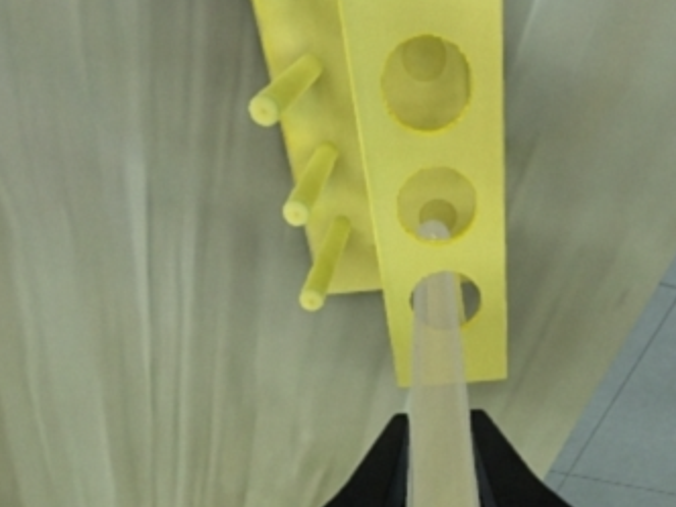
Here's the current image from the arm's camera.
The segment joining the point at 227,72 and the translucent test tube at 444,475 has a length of 188 mm.
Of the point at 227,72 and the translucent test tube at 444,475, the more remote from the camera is the point at 227,72.
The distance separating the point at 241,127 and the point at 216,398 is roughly 154 mm.
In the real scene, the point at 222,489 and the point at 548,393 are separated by 217 mm, point to point.
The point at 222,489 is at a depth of 340 mm.
